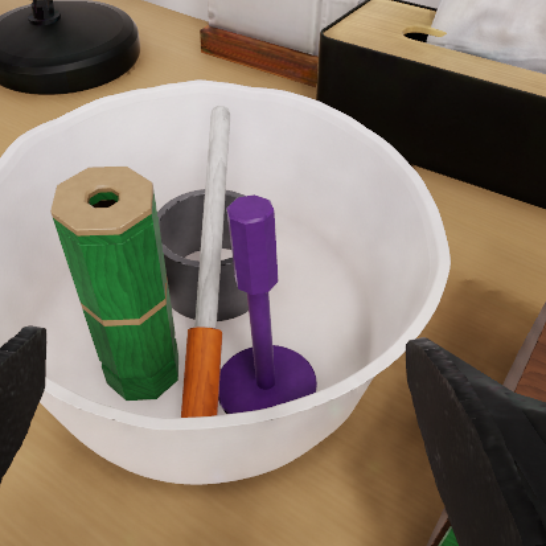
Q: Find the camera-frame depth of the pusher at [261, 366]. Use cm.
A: 30 centimeters
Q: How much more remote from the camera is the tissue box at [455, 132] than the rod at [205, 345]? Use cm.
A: 14 centimeters
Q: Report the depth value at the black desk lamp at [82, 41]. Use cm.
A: 54 centimeters
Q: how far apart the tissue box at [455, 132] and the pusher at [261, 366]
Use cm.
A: 24 centimeters
